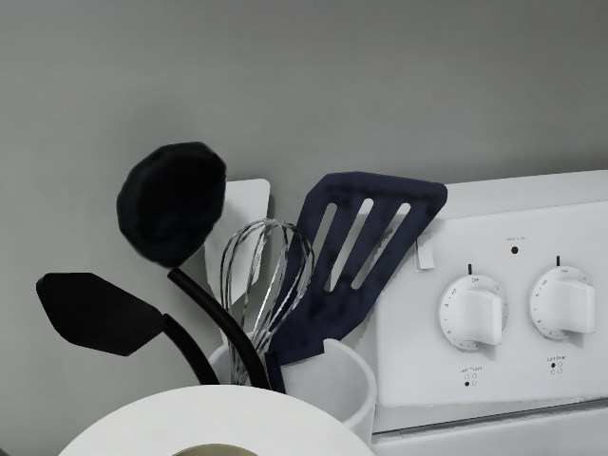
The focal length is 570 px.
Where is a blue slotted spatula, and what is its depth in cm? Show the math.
Pixel: (288, 348)
Edge pixels: (264, 358), (392, 175)
Apparent size = sqrt((392 - 264)**2 + (358 - 175)**2) = 223 px
Real size ~ 16.2 cm
Depth = focal length * real size / apparent size = 570 * 16.2 / 223 = 41.4 cm
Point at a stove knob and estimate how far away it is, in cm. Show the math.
Pixel: (565, 291)
Edge pixels: (561, 266), (561, 339)
Apparent size = 339 - 266 = 73 px
Real size ~ 5.5 cm
Depth = focal length * real size / apparent size = 570 * 5.5 / 73 = 42.9 cm
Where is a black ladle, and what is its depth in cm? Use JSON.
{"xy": [189, 196], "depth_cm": 36.0}
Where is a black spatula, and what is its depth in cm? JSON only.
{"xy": [93, 309], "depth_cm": 27.2}
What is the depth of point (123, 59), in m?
0.418
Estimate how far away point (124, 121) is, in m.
0.435
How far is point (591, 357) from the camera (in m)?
0.441
